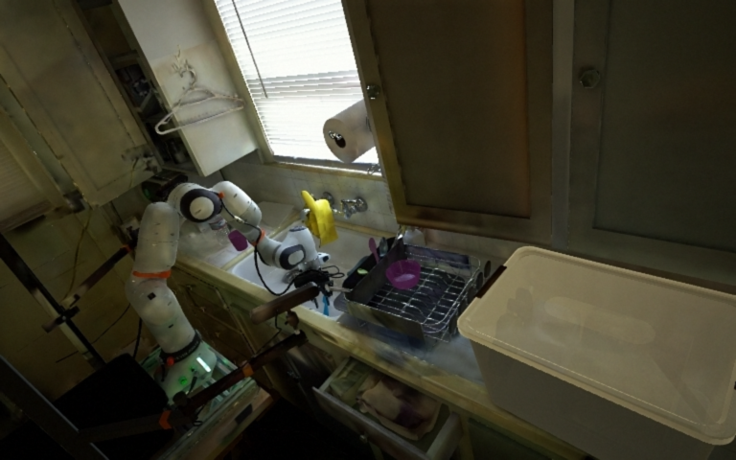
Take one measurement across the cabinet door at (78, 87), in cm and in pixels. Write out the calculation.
Actual size: about 39.4 cm
Edge pixels: (27, 116), (108, 71)
Size in the image = sqrt((108 - 27)^2 + (116 - 71)^2) = 93 px
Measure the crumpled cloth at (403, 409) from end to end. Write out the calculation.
Actual size: about 21.2 cm
Edge pixels: (367, 391), (434, 425)
Size in the image = sqrt((434 - 367)^2 + (425 - 391)^2) = 75 px
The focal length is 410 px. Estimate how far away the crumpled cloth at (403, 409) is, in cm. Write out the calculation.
Distance from the camera = focal length * actual size / size in the image = 410 * 21.2 / 75 = 115.9 cm
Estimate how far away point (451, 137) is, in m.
0.929
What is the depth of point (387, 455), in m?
1.647
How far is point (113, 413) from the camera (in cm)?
120.1
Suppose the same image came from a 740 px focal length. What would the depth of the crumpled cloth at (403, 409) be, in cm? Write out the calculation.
Distance from the camera = focal length * actual size / size in the image = 740 * 21.2 / 75 = 209.2 cm
